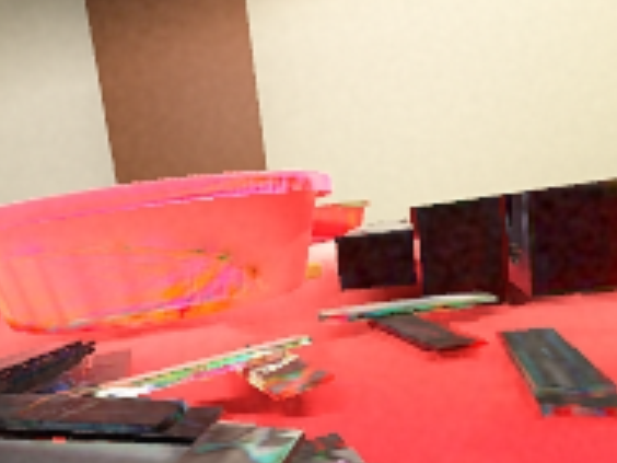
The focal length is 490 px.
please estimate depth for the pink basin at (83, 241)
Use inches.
6.0

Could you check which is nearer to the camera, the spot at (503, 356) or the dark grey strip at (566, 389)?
dark grey strip at (566, 389)

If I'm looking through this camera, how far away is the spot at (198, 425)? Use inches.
2.2

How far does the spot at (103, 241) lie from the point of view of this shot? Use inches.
6.1

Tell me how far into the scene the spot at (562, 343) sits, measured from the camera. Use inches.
3.6

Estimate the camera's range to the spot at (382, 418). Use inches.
2.8

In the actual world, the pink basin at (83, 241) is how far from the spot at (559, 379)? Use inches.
5.4

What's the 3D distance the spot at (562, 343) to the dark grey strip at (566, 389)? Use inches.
0.9

